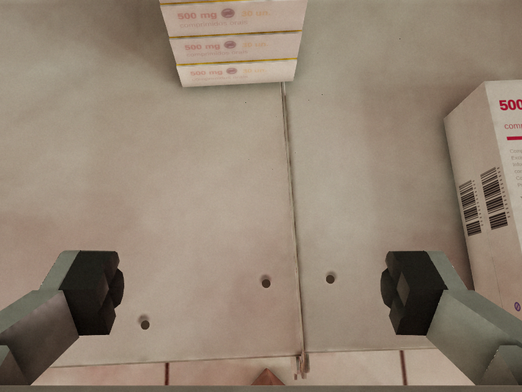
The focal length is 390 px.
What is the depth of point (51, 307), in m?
0.10
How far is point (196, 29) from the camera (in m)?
0.20
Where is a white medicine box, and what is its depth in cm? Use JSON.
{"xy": [238, 41], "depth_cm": 21.0}
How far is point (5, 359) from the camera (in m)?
0.08
